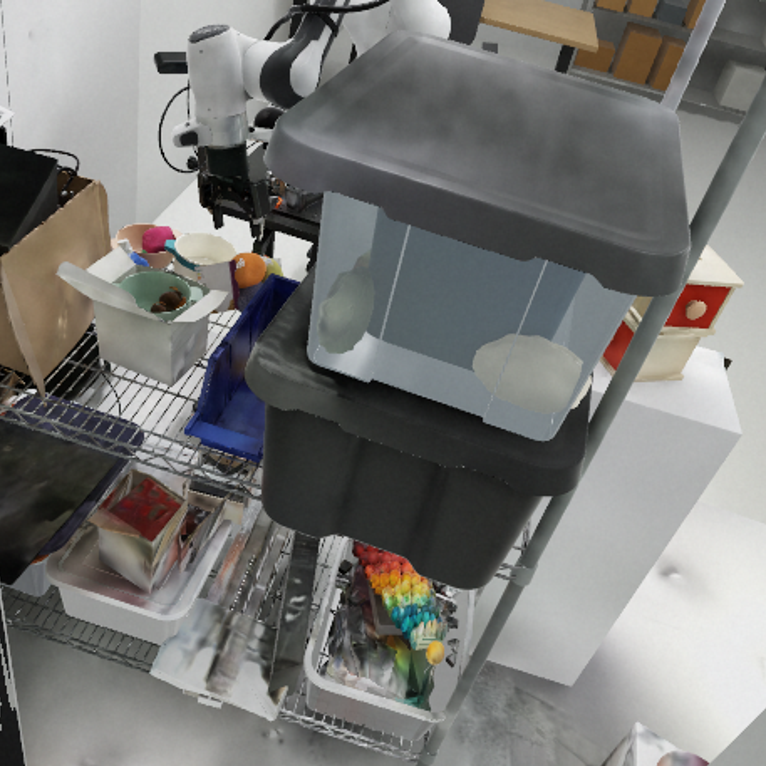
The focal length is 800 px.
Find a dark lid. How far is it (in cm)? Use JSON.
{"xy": [448, 126], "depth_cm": 89.3}
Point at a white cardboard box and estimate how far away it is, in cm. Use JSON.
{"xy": [121, 339], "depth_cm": 131.9}
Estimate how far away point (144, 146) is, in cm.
288.0
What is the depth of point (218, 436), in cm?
120.1
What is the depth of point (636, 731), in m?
1.615
